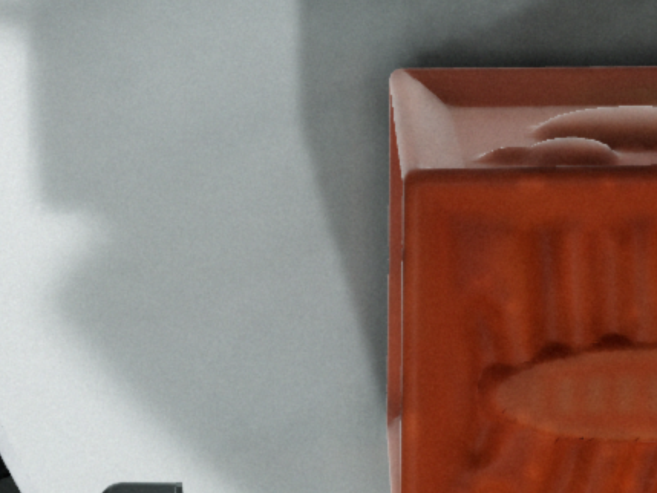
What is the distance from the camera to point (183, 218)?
25.4 cm

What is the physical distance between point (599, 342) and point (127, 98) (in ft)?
0.258

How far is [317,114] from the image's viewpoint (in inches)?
9.81

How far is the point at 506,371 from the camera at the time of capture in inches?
8.07

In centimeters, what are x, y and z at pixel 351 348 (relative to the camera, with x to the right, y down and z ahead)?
(0.3, 1.5, 25.9)

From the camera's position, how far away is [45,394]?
262 mm

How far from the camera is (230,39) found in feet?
0.807

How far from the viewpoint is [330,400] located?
0.859 feet

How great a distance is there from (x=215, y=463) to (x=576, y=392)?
7.6 centimetres

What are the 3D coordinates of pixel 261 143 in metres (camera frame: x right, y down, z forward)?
(-0.009, -0.014, 0.250)

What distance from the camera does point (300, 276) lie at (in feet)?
0.841

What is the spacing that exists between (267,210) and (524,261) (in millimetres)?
60

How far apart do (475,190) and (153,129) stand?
67 millimetres

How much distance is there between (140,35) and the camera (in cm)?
24.6

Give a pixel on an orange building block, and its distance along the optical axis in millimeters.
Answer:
(596, 437), 207 millimeters
